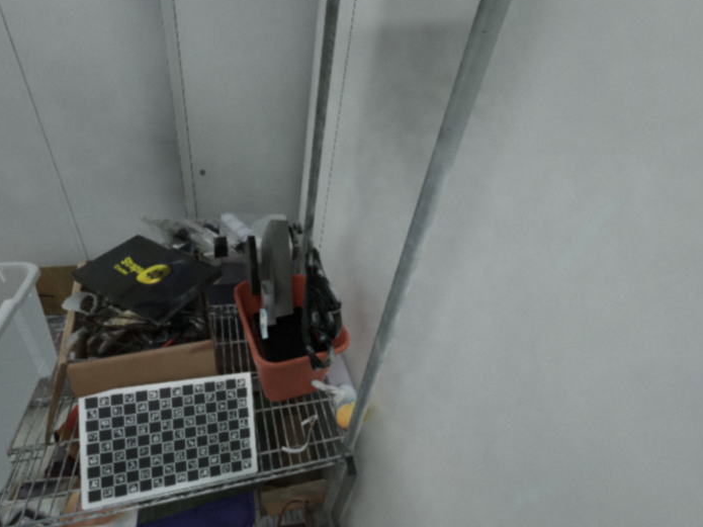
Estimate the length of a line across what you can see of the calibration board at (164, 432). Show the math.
Actual size ≈ 19.9 cm
Opposite edges: (159, 383), (172, 490)
Size in the image = √((172 − 159)² + (490 − 383)²) = 108 px
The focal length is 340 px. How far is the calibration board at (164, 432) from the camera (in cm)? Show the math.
Depth = focal length × actual size / size in the image = 340 × 19.9 / 108 = 62.6 cm
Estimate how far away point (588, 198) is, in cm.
30.1
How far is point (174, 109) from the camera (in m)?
1.186
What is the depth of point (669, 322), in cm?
24.9
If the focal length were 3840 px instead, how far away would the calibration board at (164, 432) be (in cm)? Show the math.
Depth = focal length × actual size / size in the image = 3840 × 19.9 / 108 = 707.6 cm
